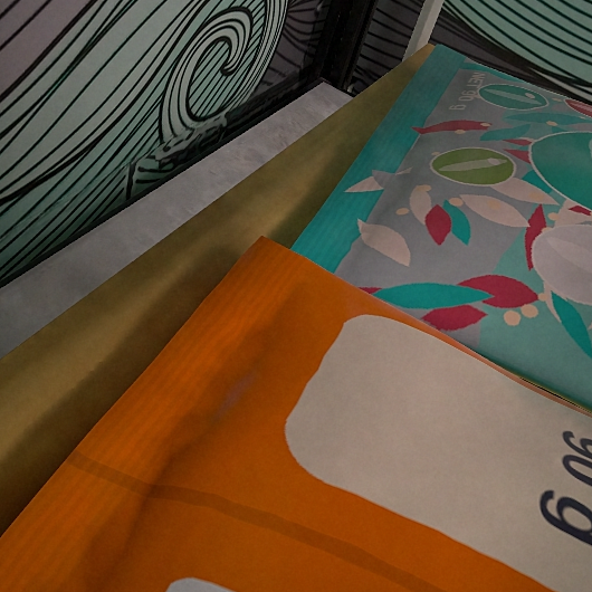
1. If I'm looking through this camera, how far away is point (589, 63)?
From the viewpoint of this photo, point (589, 63) is 59.4 cm away.
2. Is it point (392, 492) or point (158, 196) that's farther from the camera?
Between point (158, 196) and point (392, 492), the one that lies farther from the camera is point (158, 196).
3. how far away is point (564, 576) from the camera in this shot
The estimated depth of point (564, 576) from the camera is 10.7 cm.
4. Taking depth into account, what's the distance between point (178, 5) and point (589, 63)?
The segment joining point (178, 5) and point (589, 63) has a length of 30.5 cm.
5. I need to know: is point (178, 5) over 70 cm from the camera?
no
6. How much distance separates the camera from point (550, 467)?
Seen from the camera, point (550, 467) lies at a depth of 12.3 cm.
